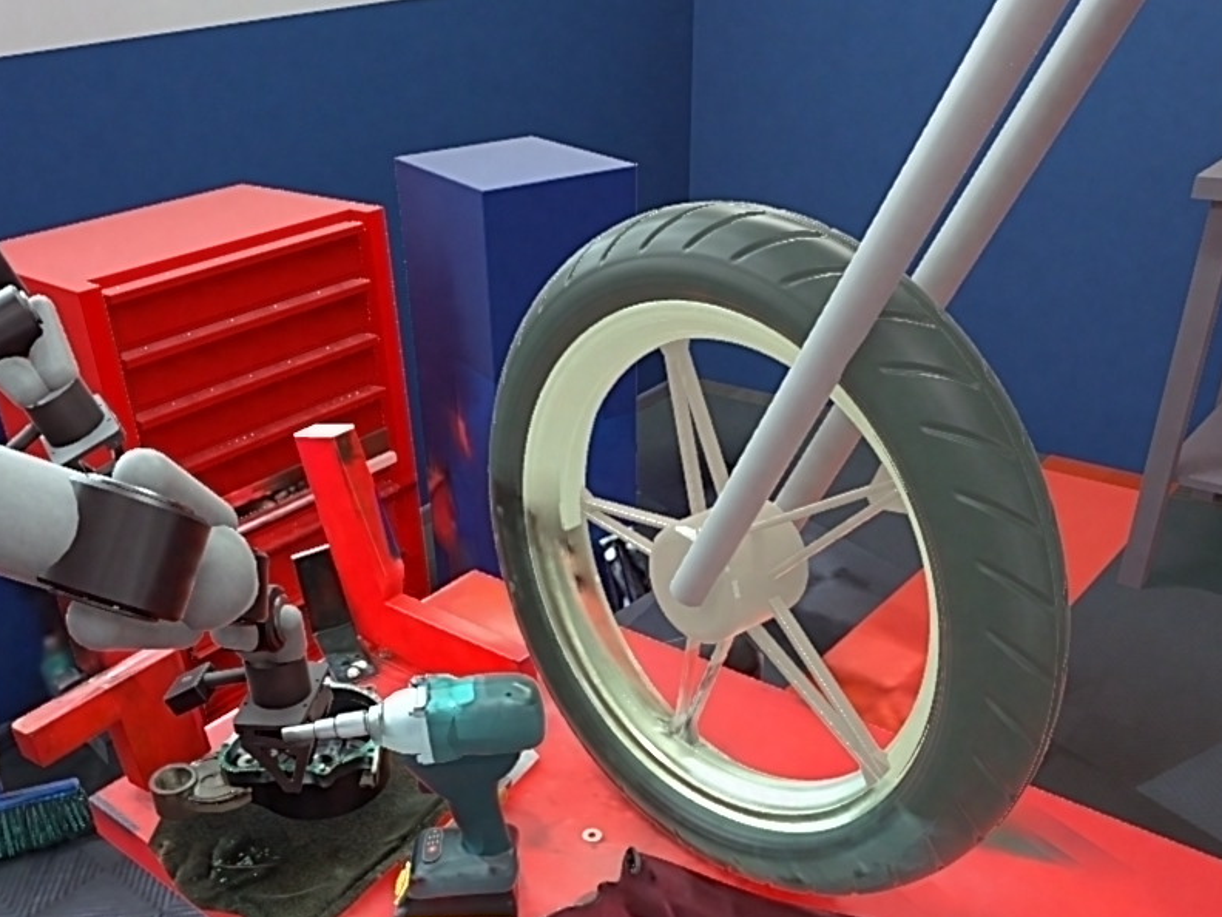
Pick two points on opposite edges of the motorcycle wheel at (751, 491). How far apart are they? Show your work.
Real span ≈ 54.6 cm
Edges: (618, 225), (941, 870)
Span in the image = √((941 − 618)² + (870 − 225)²) = 721 px
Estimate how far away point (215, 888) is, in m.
1.110
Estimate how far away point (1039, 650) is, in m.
0.764
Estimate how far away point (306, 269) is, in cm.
209.2
